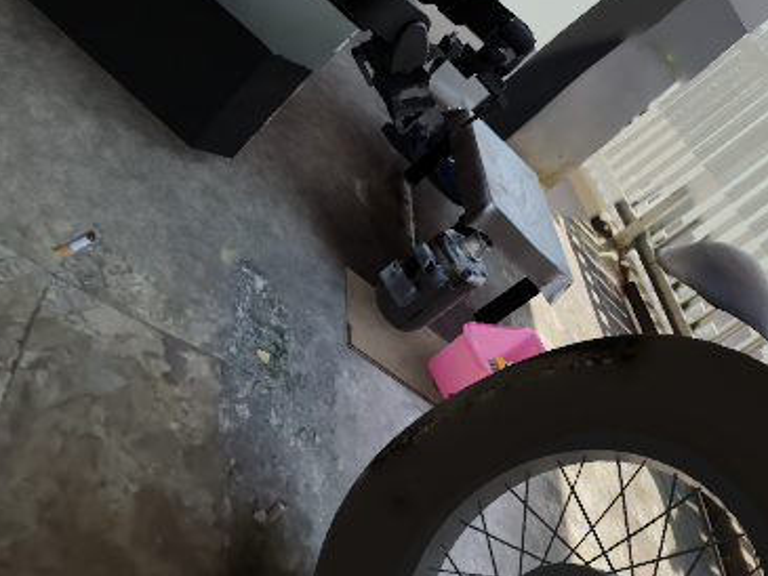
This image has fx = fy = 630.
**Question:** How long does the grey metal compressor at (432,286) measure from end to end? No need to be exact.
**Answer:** It comes to about 23 cm.

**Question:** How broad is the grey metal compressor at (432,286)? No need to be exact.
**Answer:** That'd be about 12 cm.

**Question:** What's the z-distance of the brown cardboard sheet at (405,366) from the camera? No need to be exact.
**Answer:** Looks like 107 cm.

